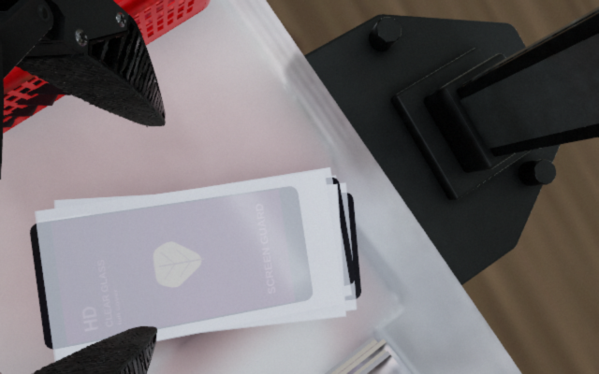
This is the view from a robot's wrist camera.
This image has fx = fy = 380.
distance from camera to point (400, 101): 76.5 centimeters.
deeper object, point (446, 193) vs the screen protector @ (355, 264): Point (446, 193).
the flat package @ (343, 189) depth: 26.4 centimeters.
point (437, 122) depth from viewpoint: 76.3 centimeters.
